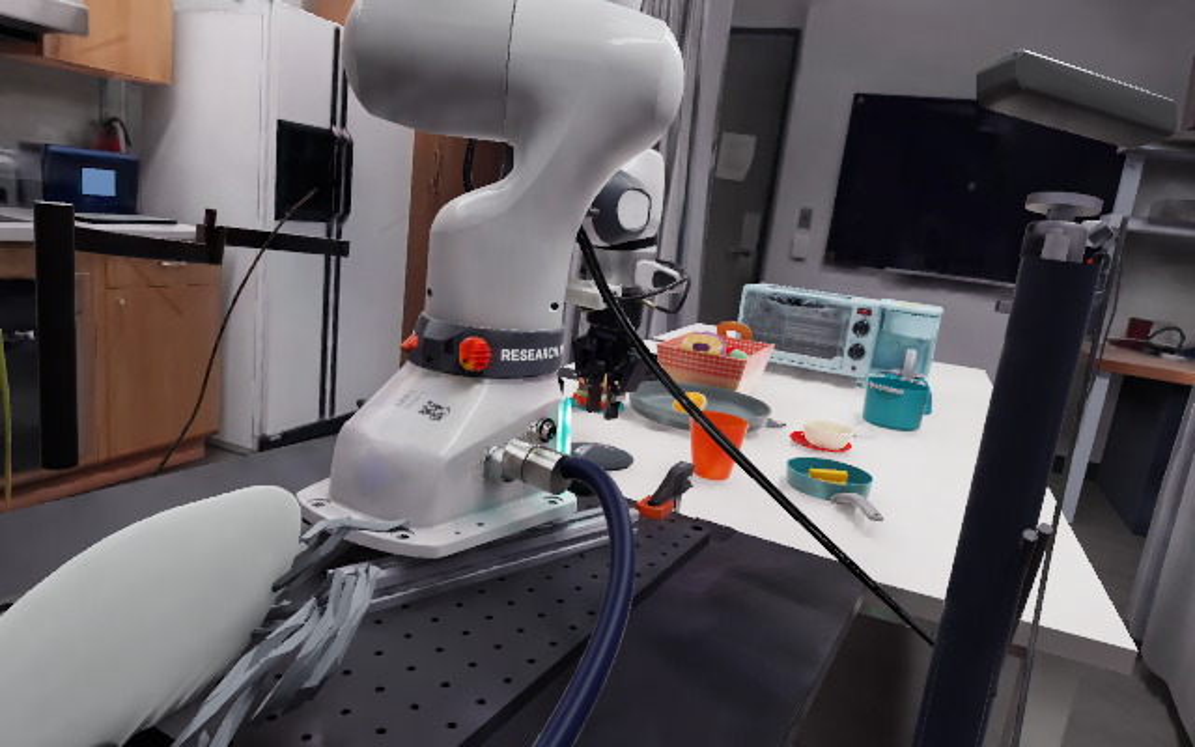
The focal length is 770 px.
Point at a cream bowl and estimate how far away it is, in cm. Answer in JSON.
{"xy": [811, 428], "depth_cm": 123.1}
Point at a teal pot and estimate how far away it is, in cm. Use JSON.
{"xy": [904, 411], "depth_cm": 142.8}
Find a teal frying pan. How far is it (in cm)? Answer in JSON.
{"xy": [859, 497], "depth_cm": 94.8}
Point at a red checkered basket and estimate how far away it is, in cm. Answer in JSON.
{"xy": [714, 363], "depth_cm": 146.0}
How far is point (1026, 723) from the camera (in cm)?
78.3
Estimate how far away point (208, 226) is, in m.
0.93
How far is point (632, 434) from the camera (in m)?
1.21
